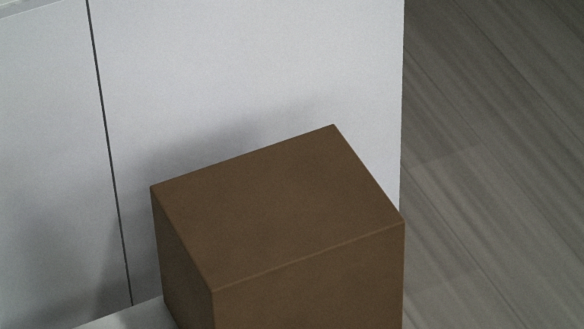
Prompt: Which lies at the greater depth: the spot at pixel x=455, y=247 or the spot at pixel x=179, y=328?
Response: The spot at pixel x=455, y=247

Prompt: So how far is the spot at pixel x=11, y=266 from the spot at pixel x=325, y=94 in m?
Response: ~0.48 m

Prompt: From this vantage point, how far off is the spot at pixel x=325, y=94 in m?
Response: ~2.13 m

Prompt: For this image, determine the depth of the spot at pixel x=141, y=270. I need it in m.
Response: ~2.19 m

